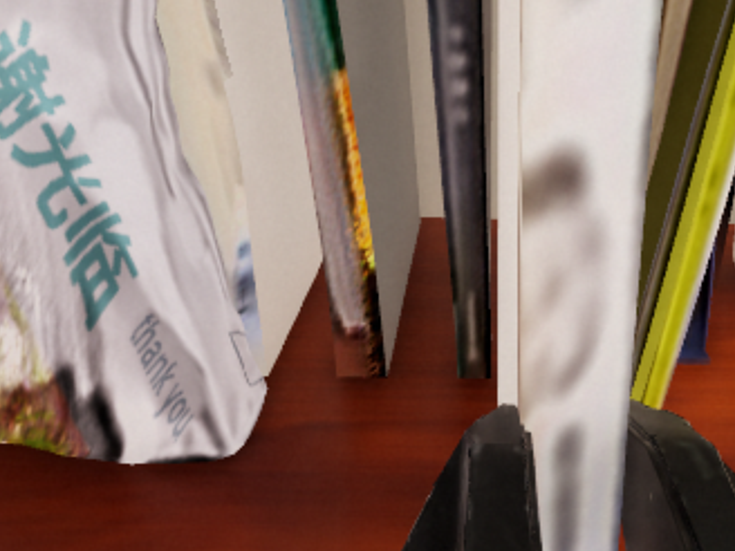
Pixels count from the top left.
How much farther from the camera is the upright book at x=729, y=119 than pixel x=532, y=184?
Options: 11.9 cm | 4.3 cm | 7.1 cm
11.9 cm
how far away is pixel x=373, y=305 from the camera in this shot
Options: 29.6 cm | 76.7 cm | 123.4 cm | 47.7 cm
29.6 cm
Is pixel x=677, y=464 set back farther from the camera than pixel x=480, y=41?
Options: Yes | No
No
Give me the range from the camera to pixel x=706, y=133.
Options: 38.8 cm | 10.0 cm | 19.7 cm
19.7 cm
